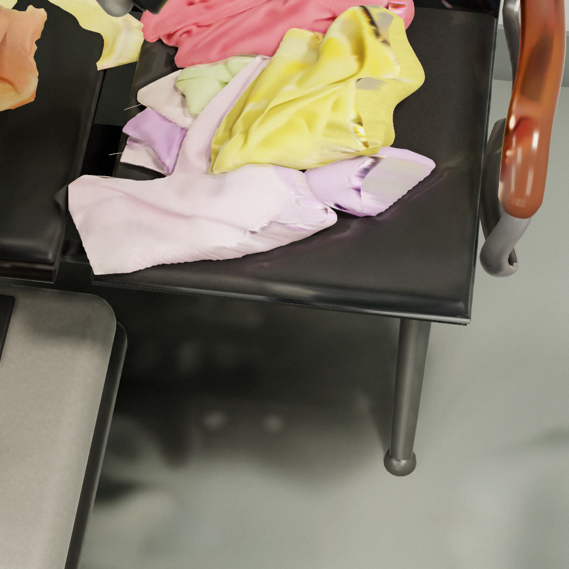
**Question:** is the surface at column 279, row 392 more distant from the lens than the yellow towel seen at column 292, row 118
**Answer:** Yes

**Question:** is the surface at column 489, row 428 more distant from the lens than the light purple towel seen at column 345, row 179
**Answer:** Yes

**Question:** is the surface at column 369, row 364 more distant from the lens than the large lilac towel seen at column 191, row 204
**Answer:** Yes

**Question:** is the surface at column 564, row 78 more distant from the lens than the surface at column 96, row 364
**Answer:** Yes

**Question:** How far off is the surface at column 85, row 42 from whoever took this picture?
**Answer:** 267 cm

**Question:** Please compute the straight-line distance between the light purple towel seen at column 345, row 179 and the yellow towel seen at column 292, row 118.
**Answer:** 11 cm

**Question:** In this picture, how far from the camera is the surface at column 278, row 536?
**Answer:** 274 cm

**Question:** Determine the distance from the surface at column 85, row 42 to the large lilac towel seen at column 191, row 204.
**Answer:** 35 cm

